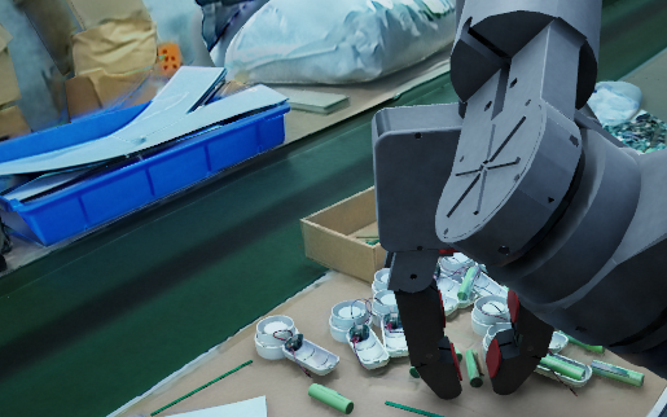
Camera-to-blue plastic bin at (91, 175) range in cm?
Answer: 124.4
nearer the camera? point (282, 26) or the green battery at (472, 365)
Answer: green battery at (472, 365)
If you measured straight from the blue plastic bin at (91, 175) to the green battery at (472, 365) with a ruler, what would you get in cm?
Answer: 72.1
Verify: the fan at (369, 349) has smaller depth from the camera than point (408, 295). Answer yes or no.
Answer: No
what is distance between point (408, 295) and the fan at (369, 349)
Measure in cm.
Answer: 17.4
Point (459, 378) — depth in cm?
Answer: 74.5
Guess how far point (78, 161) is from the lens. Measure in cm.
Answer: 137.1
